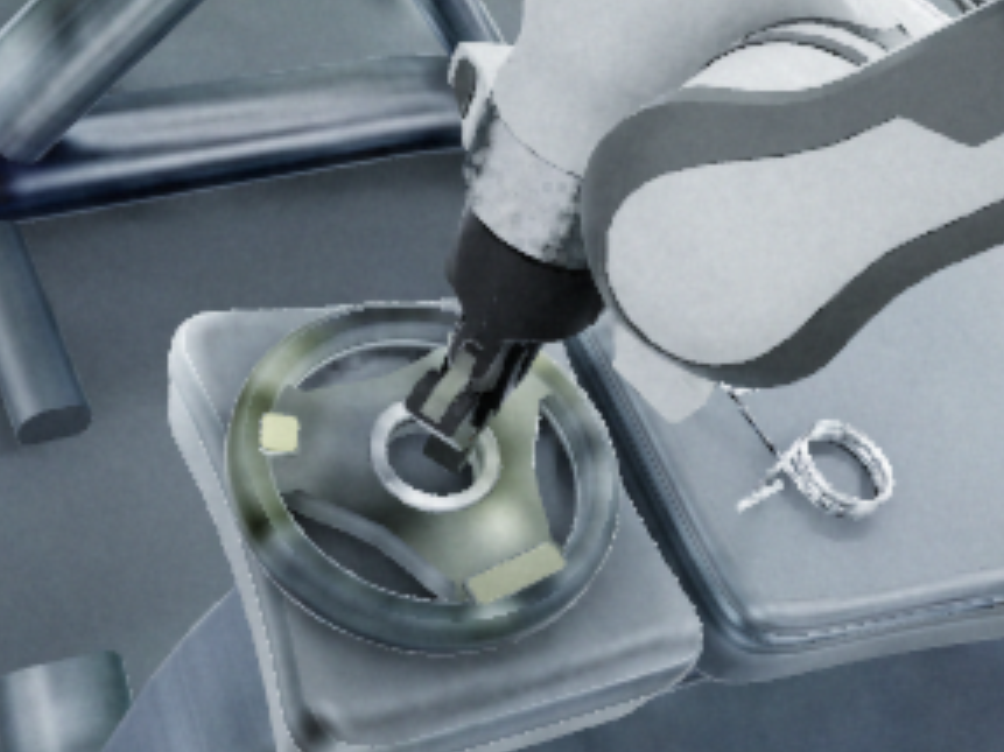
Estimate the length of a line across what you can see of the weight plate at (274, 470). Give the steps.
Real span ≈ 20.3 cm
Edges: (241, 391), (598, 570)
Span in pixels = √((598 − 241)² + (570 − 391)²) = 399 px
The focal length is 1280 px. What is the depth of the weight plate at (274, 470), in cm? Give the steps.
Distance = focal length × real span / span in pixels = 1280 × 20.3 / 399 = 65.1 cm
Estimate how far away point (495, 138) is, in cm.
51.1
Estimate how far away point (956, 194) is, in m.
0.351
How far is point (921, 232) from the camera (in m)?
0.360
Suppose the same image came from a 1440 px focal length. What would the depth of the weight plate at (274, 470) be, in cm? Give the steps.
Distance = focal length × real span / span in pixels = 1440 × 20.3 / 399 = 73.3 cm
